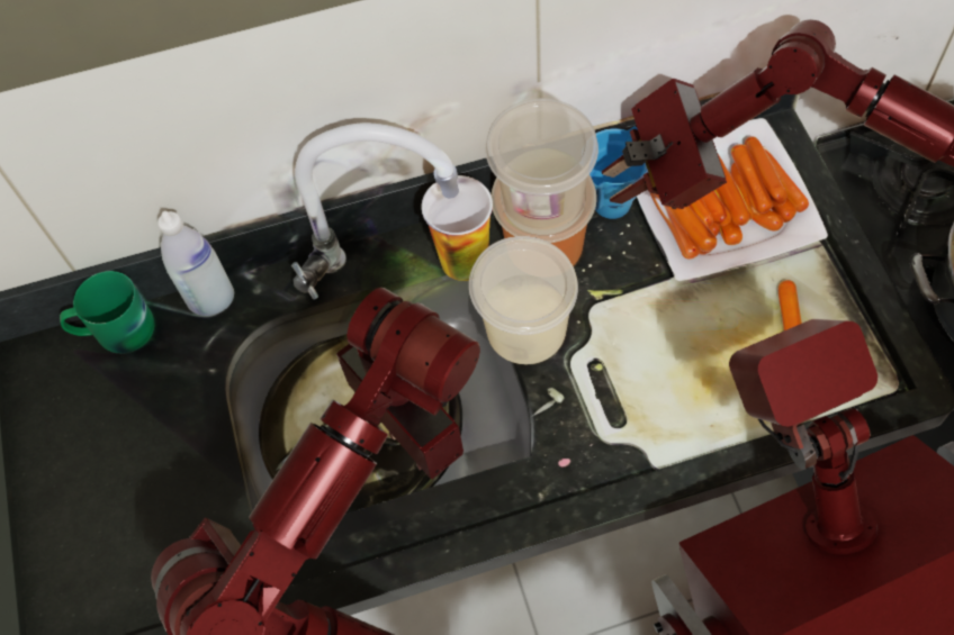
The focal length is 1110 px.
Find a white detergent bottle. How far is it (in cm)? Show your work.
Location: (192, 278)
Endpoints: (169, 275), (213, 249)
Apparent size = sqrt((213 - 169)^2 + (275 - 249)^2) = 51 px
Actual size ≈ 6.4 cm
Depth = focal length * actual size / apparent size = 1110 * 6.4 / 51 = 139.3 cm
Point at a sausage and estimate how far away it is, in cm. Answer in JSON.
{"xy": [743, 161], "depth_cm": 155.9}
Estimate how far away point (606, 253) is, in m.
1.547
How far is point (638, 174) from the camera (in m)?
1.552
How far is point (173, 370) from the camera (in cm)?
147.4
